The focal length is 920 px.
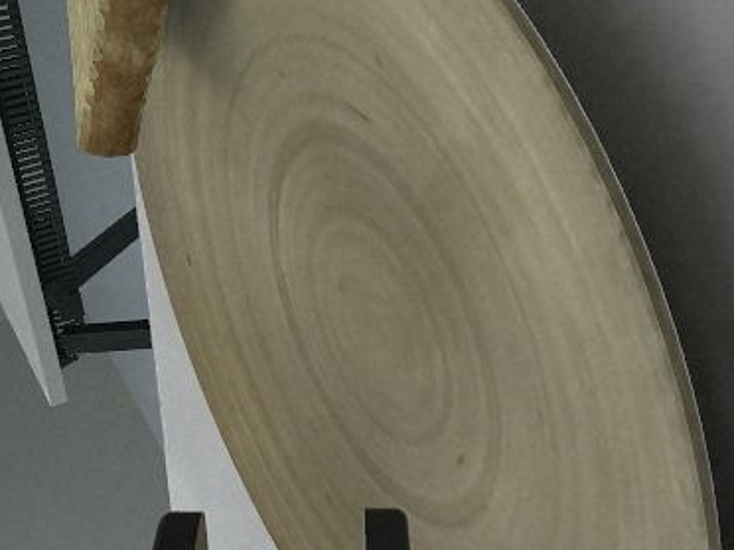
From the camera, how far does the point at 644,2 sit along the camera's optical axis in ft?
0.545

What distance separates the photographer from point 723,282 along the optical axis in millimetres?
172

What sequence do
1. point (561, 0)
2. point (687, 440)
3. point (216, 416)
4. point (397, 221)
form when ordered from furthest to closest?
point (216, 416) → point (397, 221) → point (561, 0) → point (687, 440)

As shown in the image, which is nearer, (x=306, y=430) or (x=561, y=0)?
(x=561, y=0)

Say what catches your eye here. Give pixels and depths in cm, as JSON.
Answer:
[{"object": "bread", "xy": [111, 34], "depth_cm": 26.3}]

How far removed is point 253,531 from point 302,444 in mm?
189

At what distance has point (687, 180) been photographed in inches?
6.74

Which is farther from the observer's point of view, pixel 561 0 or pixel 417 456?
pixel 417 456

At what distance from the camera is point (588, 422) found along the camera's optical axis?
193 millimetres

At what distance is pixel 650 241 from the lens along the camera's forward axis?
18.5 centimetres

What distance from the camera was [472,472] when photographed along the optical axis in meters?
0.264

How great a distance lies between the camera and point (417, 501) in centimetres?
30.3

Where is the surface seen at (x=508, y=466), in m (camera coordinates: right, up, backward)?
(0.037, -0.050, -0.242)

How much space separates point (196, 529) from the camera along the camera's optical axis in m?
0.131

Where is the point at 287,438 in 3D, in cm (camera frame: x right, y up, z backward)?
(-3.3, -6.7, -37.7)

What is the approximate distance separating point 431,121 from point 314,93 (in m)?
0.065

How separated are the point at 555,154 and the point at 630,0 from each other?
0.106ft

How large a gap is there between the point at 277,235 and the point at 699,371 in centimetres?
18.2
